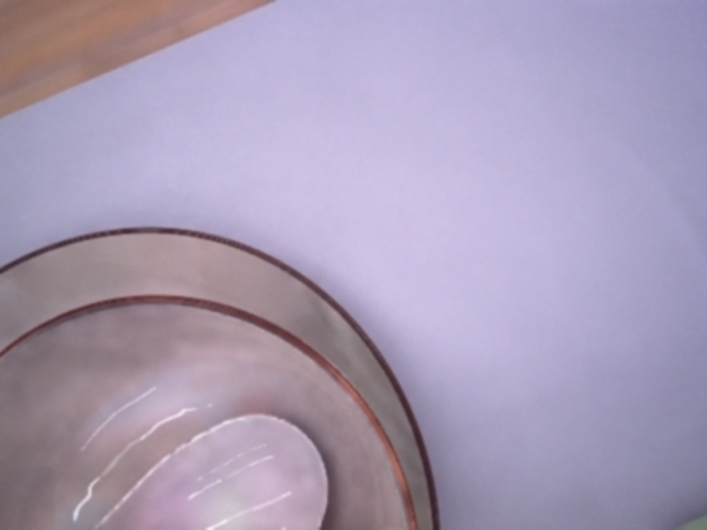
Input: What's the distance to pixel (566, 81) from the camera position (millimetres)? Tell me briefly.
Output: 198 millimeters from the camera.
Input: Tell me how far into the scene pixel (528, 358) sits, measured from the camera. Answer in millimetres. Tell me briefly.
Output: The camera is 181 millimeters from pixel (528, 358).
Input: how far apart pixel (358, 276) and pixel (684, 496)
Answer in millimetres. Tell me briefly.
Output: I'd say 129 millimeters.
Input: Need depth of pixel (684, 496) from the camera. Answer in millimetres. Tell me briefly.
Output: I'd say 171 millimeters.
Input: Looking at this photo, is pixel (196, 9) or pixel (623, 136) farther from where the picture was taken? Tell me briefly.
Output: That would be pixel (196, 9).
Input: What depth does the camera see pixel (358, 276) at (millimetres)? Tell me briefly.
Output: 190 millimeters from the camera.
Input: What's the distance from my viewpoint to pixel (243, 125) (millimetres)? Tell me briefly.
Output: Its depth is about 203 millimeters.
